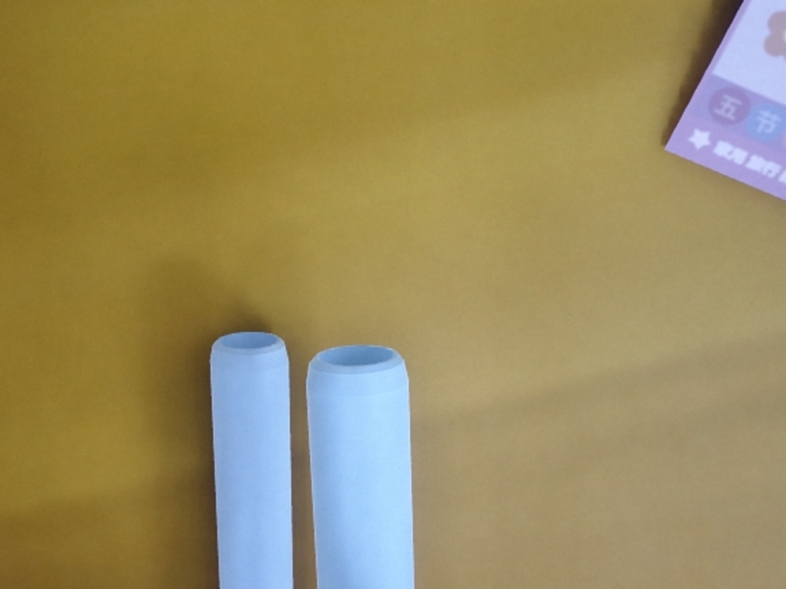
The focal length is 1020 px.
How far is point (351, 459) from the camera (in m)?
0.130
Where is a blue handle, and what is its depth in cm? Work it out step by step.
Pixel: (248, 481)
Edge pixels: (218, 553), (292, 550)
Span in the image = √((292 − 218)² + (553 − 550)²) = 74 px
Real span ≈ 1.3 cm
Depth = focal length × real span / span in the image = 1020 × 1.3 / 74 = 17.9 cm
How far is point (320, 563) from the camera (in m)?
0.139
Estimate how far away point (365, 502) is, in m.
0.132
